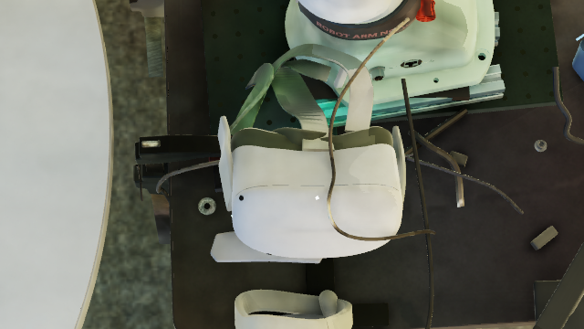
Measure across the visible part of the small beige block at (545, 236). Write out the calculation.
True size ≈ 3.0 cm
Edge pixels: (532, 247), (554, 229)
Size in pixels = √((554 - 532)² + (247 - 229)²) = 28 px
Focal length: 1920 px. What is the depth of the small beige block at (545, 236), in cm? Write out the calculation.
Distance = focal length · true size / size in pixels = 1920 · 3.0 / 28 = 205.7 cm
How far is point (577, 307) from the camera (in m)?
1.995
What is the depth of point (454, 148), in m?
2.063
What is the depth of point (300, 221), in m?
1.806
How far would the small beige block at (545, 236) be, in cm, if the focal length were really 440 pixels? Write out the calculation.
Distance = focal length · true size / size in pixels = 440 · 3.0 / 28 = 47.1 cm
